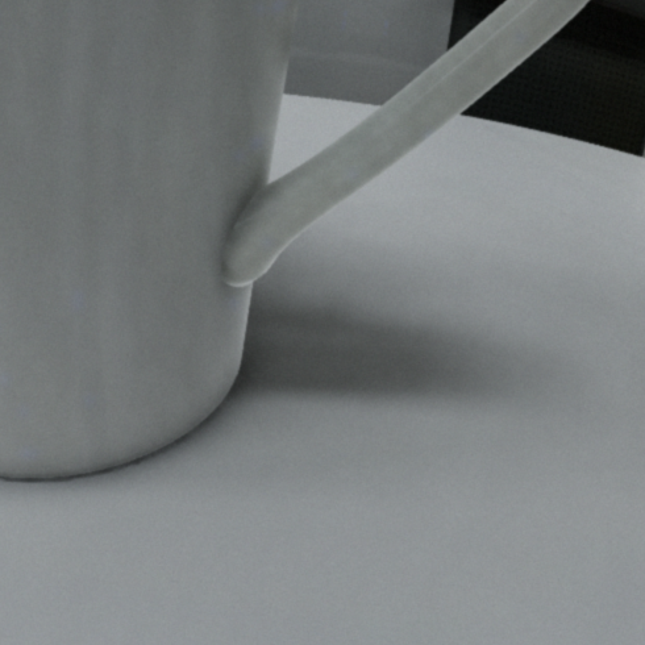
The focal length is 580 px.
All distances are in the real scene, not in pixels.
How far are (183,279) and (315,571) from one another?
0.132 feet

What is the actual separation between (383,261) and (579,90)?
0.701 meters

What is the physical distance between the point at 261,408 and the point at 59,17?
0.223ft

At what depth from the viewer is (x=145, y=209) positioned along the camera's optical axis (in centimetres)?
6.0

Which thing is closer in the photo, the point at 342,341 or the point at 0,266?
the point at 0,266

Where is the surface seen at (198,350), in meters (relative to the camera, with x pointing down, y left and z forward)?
(0.004, 0.017, 0.078)

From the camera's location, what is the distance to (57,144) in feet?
0.163

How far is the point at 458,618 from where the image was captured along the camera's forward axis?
0.064m

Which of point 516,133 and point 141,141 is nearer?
point 141,141

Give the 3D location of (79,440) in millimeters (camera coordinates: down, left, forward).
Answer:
(16, 32, 71)

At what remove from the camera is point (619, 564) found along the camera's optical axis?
72 mm

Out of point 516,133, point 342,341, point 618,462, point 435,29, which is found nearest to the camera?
point 618,462

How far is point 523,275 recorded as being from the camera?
16.1cm

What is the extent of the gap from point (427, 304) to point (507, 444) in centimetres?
4.9

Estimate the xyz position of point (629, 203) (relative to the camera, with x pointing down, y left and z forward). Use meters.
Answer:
(-0.064, -0.167, 0.277)

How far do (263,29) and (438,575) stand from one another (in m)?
0.071

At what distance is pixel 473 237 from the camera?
7.21 inches

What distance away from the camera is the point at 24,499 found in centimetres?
6.9

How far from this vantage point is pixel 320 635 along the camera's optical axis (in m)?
0.060

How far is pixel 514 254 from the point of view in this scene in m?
0.175

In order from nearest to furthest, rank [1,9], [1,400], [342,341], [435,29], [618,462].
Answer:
[1,9] → [1,400] → [618,462] → [342,341] → [435,29]

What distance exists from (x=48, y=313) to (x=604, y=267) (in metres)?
0.176

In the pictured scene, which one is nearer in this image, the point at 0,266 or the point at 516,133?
the point at 0,266
